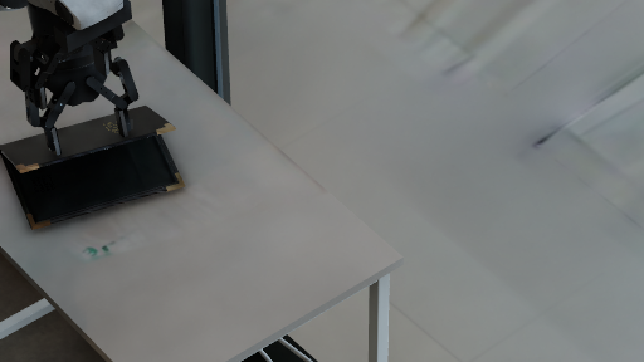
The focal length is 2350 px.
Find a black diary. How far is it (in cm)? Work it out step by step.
Pixel: (112, 166)
Endpoints: (14, 188), (165, 144)
Size in pixels = √((165 - 14)² + (188 - 144)²) = 157 px
Physical size ≈ 21.6 cm
Depth = focal length · physical size / size in pixels = 2350 · 21.6 / 157 = 323.3 cm
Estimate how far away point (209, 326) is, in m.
2.98
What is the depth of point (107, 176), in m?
3.17
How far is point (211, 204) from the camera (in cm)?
314.0
